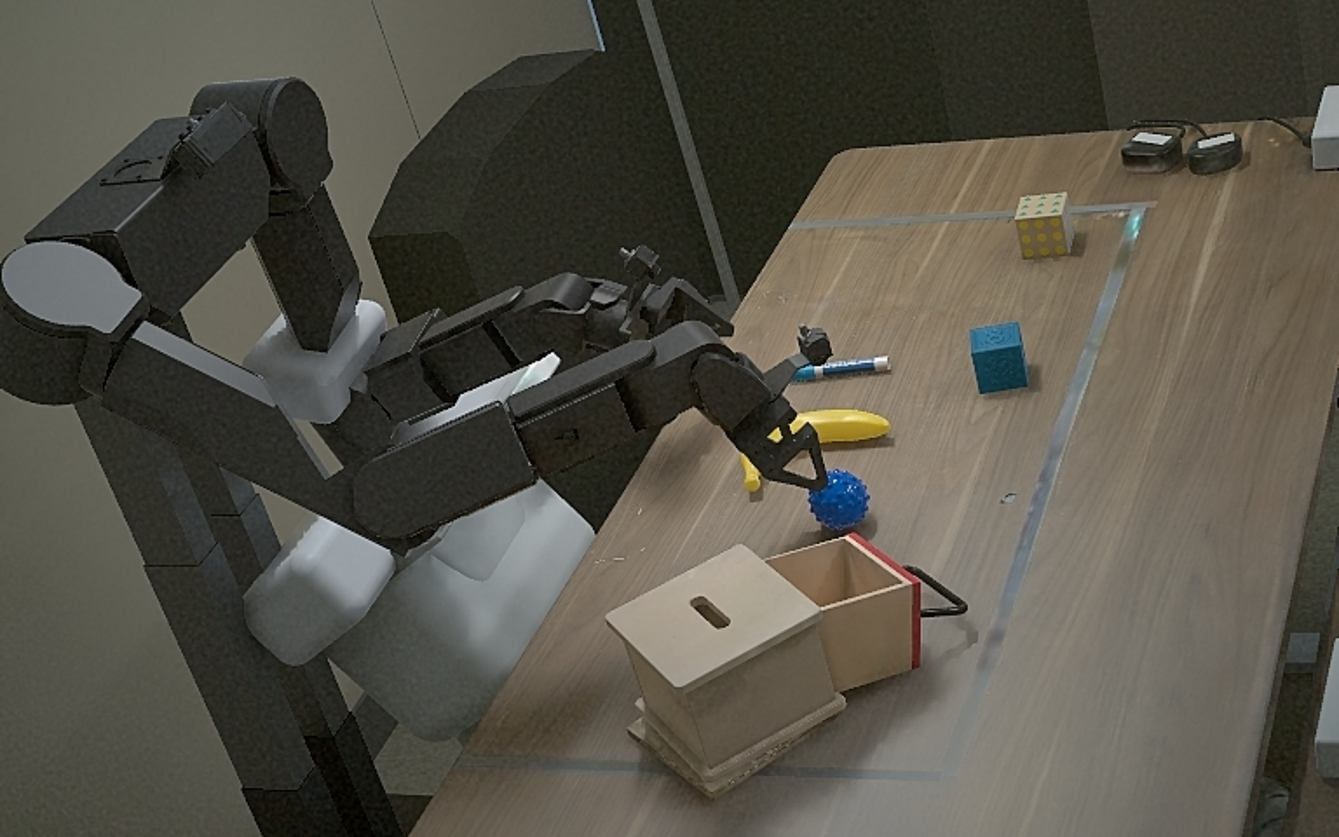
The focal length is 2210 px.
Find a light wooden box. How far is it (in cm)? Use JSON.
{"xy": [759, 665], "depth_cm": 193.8}
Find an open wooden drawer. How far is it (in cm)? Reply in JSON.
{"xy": [853, 602], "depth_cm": 197.4}
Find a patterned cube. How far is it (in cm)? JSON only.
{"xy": [1046, 229], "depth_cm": 261.9}
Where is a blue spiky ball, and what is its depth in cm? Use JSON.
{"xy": [837, 508], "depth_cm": 222.7}
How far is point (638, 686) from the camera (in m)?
2.051
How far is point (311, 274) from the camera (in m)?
2.454
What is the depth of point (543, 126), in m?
3.860
